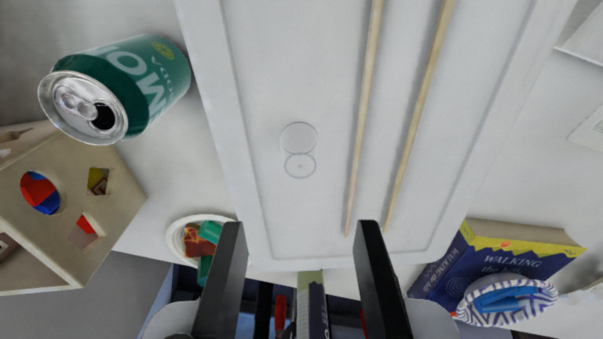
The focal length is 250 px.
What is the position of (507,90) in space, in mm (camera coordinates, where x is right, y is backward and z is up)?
(126, -154, 48)

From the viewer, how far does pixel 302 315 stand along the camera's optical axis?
397 mm

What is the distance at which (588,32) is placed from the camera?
231 mm

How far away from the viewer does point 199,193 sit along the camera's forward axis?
37.5 cm

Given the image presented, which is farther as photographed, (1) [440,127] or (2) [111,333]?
(2) [111,333]

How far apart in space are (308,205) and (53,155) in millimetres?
258

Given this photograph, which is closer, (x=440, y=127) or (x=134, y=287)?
(x=440, y=127)

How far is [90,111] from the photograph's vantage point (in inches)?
6.81

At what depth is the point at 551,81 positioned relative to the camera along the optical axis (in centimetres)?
28.3

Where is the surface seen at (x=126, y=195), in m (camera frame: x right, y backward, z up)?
(-0.233, -0.336, -0.035)

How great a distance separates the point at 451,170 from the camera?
0.639ft

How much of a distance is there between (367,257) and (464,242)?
410 mm

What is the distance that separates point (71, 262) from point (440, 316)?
1.092ft

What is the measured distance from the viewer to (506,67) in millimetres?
147

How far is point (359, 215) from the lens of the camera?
22.2 cm

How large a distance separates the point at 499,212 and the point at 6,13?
0.659m

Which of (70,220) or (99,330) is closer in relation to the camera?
(70,220)
